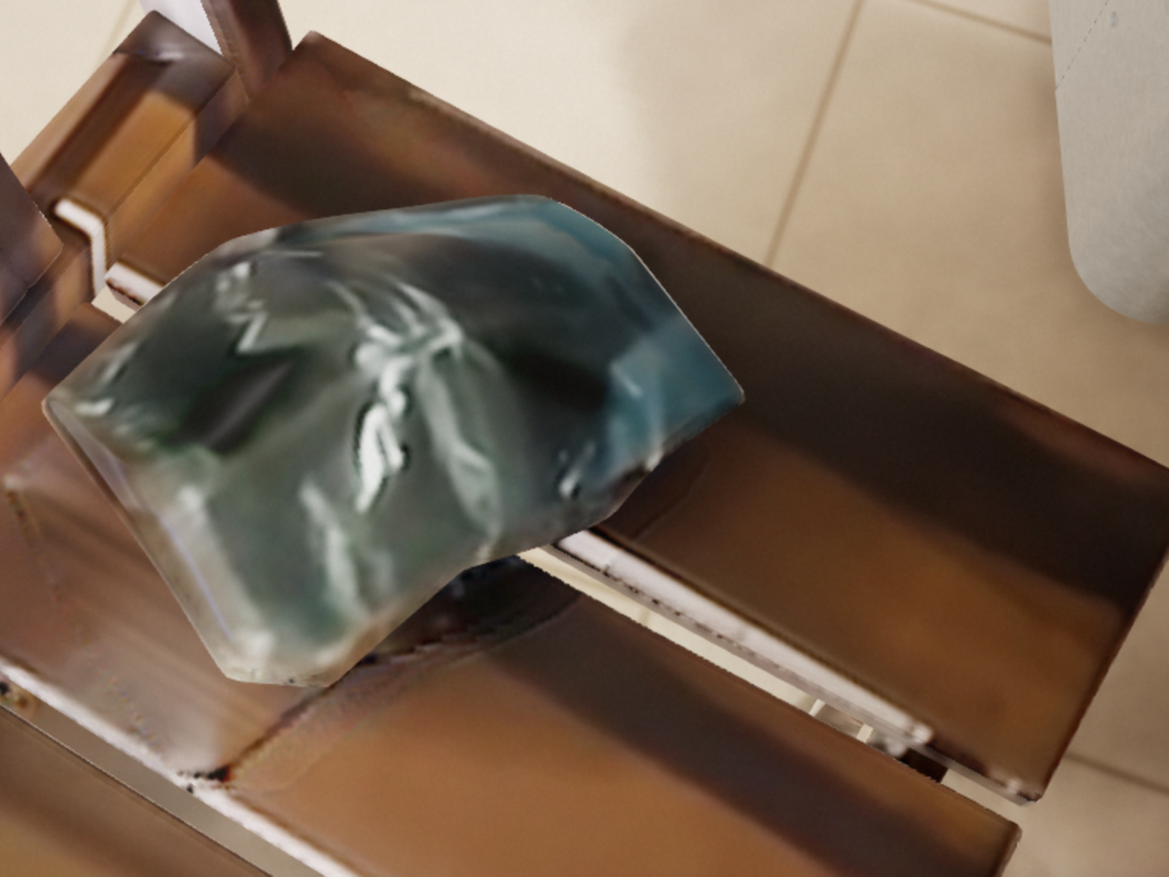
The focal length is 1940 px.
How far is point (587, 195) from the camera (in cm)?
73.5
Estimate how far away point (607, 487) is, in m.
0.622
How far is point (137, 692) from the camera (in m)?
0.671
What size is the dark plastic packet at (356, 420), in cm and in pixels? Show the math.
Real span: about 19.4 cm
Edge pixels: (151, 562), (620, 239)
Span in pixels = sqrt((620 - 151)^2 + (562 - 239)^2) = 569 px
